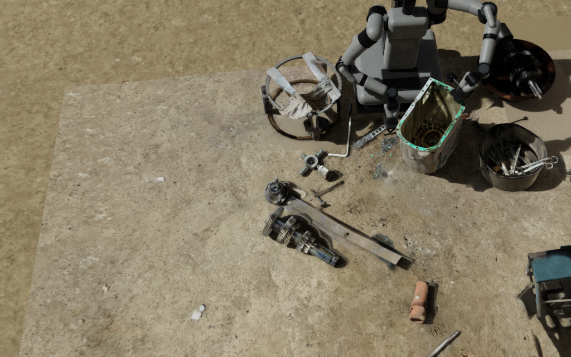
How much distance separates the camera from the gearbox housing at (426, 125)?
A) 3.4 metres
B) 5.6 metres
A) 3.4 metres
Is the splined gear shaft at (523, 64) at less than 7 metres from the camera?
A) No
B) Yes
B) Yes
How far back from the lens is the long flat metal bar at (314, 212)?
A) 2.3 metres
B) 3.3 metres
B) 3.3 metres
Tell me whether the spot at (515, 82) is closer to the camera than the blue stool at (541, 269).
A) Yes
B) No
B) No
The spot at (203, 63) vs the spot at (485, 30): how much deeper into the scene is the first?
A) 0.6 metres
B) 0.4 metres
C) 0.9 metres
C) 0.9 metres
From the camera's point of view, is the spot at (536, 269) more than 6.7 metres away?
A) Yes
B) No
B) No
Estimate the distance that separates the gearbox housing at (426, 125) and the spot at (568, 253).
A) 1.0 metres
B) 0.3 metres
C) 1.8 metres
D) 0.5 metres
A) 1.0 metres
Who's closer to the camera, the spot at (534, 25) or the spot at (530, 274)?
A) the spot at (534, 25)
B) the spot at (530, 274)
B) the spot at (530, 274)
